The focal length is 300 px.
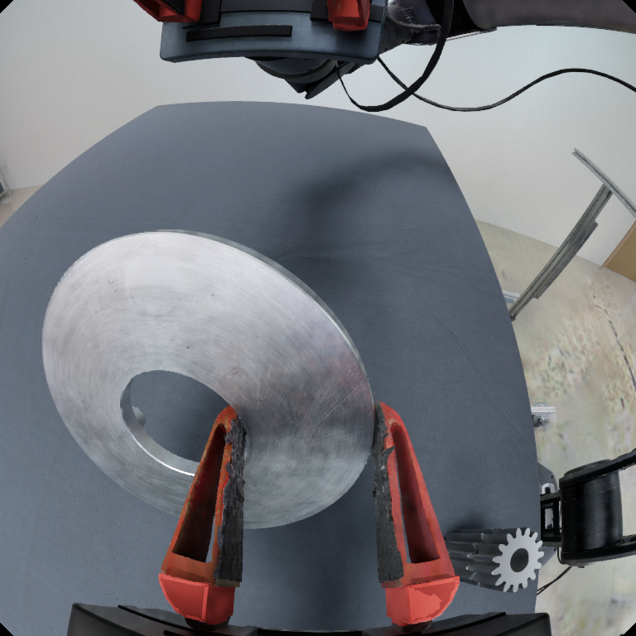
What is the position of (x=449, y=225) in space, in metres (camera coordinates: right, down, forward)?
(0.200, -0.140, 0.418)

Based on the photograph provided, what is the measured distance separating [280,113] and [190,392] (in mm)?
748

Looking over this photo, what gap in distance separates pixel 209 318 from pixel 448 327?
27.7 centimetres

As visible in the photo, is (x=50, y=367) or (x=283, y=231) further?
(x=283, y=231)

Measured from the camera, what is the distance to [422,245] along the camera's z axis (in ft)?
1.241

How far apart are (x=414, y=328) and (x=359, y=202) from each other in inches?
8.84

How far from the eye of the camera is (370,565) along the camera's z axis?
165mm

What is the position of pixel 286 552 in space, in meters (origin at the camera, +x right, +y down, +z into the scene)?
(-0.022, 0.165, 0.168)

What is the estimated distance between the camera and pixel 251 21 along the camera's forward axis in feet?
0.289

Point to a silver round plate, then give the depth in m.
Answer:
(327, 439), 0.096 m

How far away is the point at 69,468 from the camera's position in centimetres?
17.3

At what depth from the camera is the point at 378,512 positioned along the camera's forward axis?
81 mm

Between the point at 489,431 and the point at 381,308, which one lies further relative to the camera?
the point at 381,308

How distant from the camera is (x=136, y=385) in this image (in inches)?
9.00

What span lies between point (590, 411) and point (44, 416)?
7.032ft

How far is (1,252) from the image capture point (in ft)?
1.007

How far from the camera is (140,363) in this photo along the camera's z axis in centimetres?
8.6
